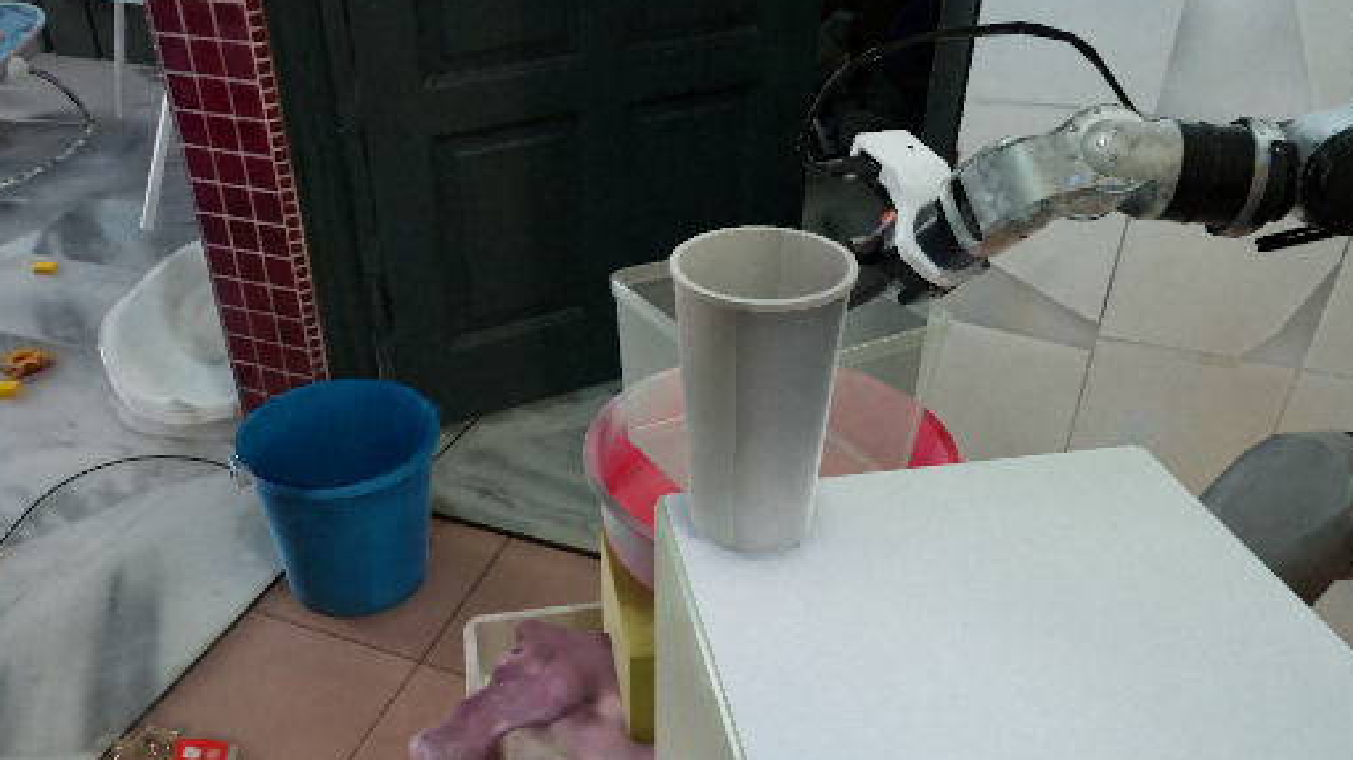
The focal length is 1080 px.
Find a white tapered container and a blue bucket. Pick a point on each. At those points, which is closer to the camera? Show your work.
White tapered container: at (737, 414), depth ≈ 51.1 cm
Blue bucket: at (356, 435), depth ≈ 167.8 cm
Comparison: 51.1 < 167.8
Answer: white tapered container
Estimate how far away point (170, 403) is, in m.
1.878
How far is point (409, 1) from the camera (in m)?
1.539
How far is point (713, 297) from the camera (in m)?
0.480
